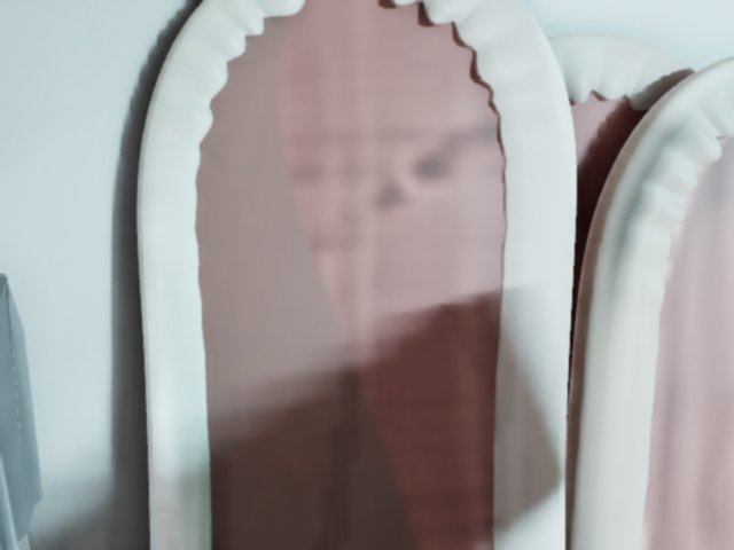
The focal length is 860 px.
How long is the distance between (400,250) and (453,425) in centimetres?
2.3

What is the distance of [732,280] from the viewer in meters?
0.12

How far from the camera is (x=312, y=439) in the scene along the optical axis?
10.7 cm

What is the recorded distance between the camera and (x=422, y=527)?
106 millimetres

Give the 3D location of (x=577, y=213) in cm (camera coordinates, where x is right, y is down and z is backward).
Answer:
(3.0, -0.9, -12.3)

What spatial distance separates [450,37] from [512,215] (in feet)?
0.08

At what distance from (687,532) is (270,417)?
0.06m

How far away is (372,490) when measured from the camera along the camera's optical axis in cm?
10.6

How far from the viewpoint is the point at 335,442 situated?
0.11 metres

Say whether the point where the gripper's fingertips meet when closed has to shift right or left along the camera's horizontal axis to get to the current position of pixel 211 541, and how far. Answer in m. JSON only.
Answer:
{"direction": "left", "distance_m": 0.024}

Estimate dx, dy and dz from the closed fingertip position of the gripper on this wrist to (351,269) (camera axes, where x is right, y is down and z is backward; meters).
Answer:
(-0.006, -0.010, -0.028)

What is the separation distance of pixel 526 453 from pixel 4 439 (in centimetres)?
6.1

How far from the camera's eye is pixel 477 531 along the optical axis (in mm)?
106

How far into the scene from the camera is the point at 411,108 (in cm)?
10.8

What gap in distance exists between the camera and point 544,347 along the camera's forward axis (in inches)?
4.23

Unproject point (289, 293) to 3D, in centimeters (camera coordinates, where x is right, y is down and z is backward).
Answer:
(-1.0, 0.2, -10.8)

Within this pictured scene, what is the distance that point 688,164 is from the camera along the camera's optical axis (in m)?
0.12

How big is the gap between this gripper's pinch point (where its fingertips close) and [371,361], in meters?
0.03

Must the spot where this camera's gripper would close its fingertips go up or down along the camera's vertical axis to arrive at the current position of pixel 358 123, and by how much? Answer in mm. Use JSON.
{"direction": "up", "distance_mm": 29}

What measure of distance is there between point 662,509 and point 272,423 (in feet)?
0.18

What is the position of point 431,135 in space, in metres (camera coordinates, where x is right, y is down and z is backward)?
(0.008, -0.017, -0.108)

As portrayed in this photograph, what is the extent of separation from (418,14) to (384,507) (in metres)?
0.06
